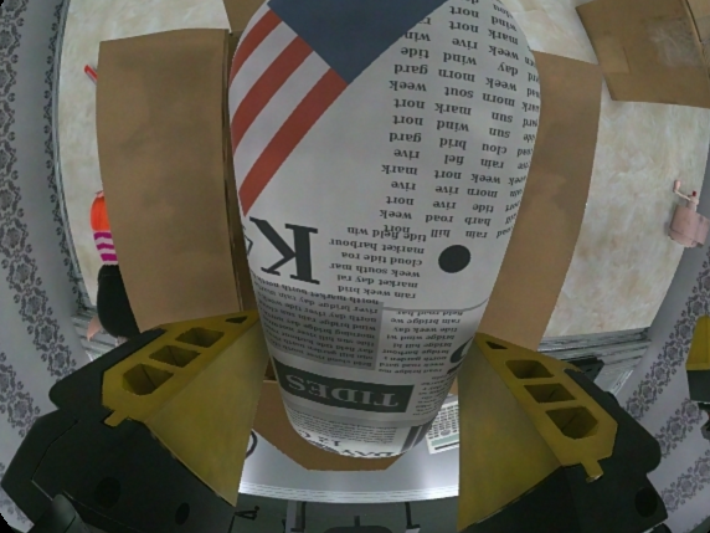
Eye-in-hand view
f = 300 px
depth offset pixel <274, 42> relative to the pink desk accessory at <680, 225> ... -10 inches
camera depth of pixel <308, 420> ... 4 inches
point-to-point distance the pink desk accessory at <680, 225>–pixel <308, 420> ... 24 inches
